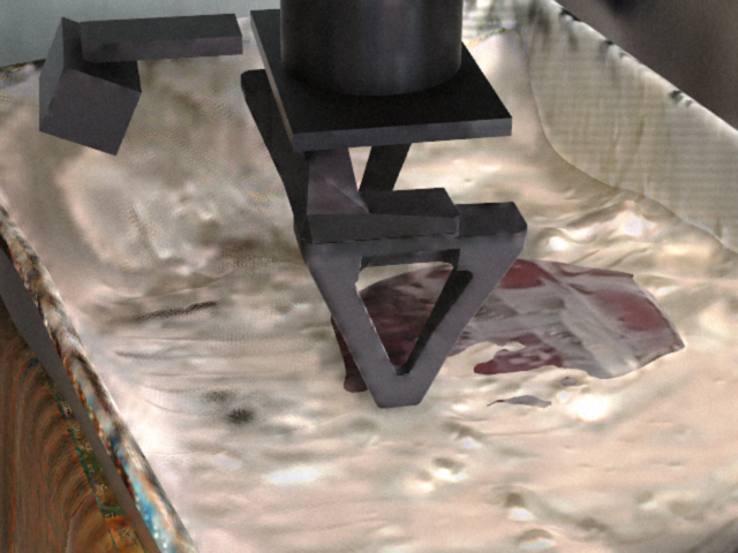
distance camera the marbled pink slab near 617,333
A. 81.2 cm
B. 122.2 cm
C. 53.9 cm
D. 35.8 cm

C

which is deeper the spot at pixel 589,66 or the spot at pixel 516,378
A. the spot at pixel 589,66
B. the spot at pixel 516,378

A

Is the camera closer to the spot at pixel 160,335 than to the spot at pixel 474,468?
A. Yes
B. No

B

Calculate the distance from the spot at pixel 610,167 to the marbled pink slab near 617,333.
A. 25.9 cm
B. 13.1 cm
C. 3.3 cm
D. 6.6 cm

B

Guess how far the spot at pixel 610,167 is from the lens.
A. 111.3 cm
B. 65.1 cm

B

How far off is the spot at pixel 474,468 from the spot at pixel 589,66?
A. 10.4 cm
B. 15.9 cm
C. 24.4 cm

C

What is the direct line distance between the spot at pixel 149,190 and the spot at pixel 516,378?
A. 18.0 cm
B. 8.4 cm

A

In three-dimensional space, how far apart are the spot at pixel 160,335 and the spot at pixel 424,483?
A. 13.0 cm
B. 6.9 cm
C. 24.2 cm

A

